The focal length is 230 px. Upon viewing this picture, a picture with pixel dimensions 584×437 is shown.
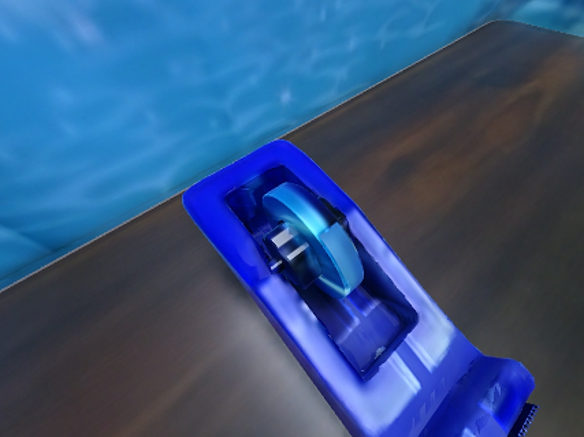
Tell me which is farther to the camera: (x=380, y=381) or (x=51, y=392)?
(x=51, y=392)

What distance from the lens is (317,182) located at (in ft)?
0.312

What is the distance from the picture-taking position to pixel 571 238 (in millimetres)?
144

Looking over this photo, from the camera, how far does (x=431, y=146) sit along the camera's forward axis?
20.2 cm

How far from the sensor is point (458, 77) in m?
0.261

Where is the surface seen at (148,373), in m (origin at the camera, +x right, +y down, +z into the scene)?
(-0.075, 0.082, 0.127)

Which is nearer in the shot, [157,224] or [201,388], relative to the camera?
[201,388]

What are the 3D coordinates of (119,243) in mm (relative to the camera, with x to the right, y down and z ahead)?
(-123, 18, 174)

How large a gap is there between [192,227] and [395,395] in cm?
15.7

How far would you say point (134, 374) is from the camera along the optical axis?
0.127 metres

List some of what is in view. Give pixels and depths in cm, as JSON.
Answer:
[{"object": "tape roll", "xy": [304, 249], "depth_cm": 7.2}]

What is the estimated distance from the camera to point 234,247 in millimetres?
82

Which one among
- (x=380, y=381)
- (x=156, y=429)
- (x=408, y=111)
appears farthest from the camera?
(x=408, y=111)

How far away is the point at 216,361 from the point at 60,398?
0.258 feet

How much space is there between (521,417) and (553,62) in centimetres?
40.8

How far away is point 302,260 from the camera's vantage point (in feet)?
0.236

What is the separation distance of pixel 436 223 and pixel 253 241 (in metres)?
0.140

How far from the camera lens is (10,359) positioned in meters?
0.138
